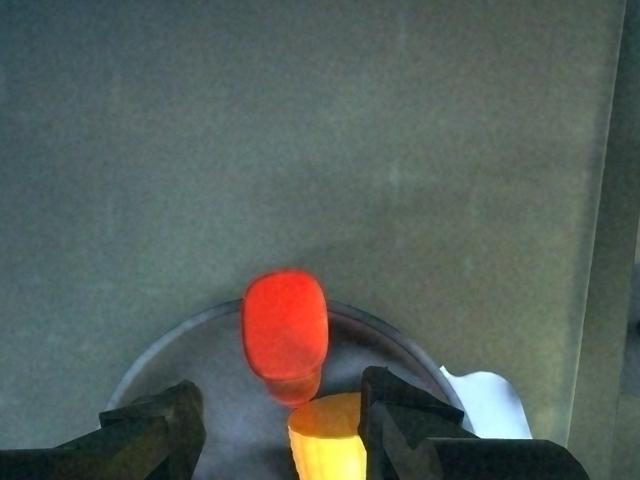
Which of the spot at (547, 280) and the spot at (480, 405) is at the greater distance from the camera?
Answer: spot at (547, 280)
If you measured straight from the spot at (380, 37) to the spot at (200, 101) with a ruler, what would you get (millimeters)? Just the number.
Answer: 83
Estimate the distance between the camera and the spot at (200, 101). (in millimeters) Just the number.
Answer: 247
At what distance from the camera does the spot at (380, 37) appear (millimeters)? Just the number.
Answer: 248
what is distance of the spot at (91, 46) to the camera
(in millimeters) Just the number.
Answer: 253
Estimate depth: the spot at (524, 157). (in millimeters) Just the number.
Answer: 237
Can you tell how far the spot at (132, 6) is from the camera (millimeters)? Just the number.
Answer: 255
